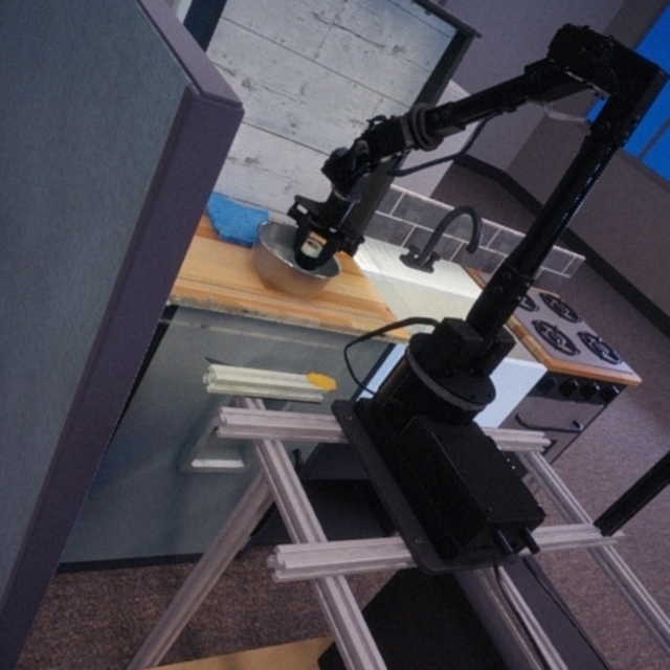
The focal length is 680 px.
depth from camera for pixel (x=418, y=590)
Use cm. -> 75.5 cm
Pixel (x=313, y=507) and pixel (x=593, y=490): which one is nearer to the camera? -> pixel (x=313, y=507)
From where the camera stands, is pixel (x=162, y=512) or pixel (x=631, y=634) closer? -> pixel (x=162, y=512)
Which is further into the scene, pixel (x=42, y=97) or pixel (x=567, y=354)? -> pixel (x=567, y=354)
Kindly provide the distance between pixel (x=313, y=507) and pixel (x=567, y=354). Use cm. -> 55.4 cm
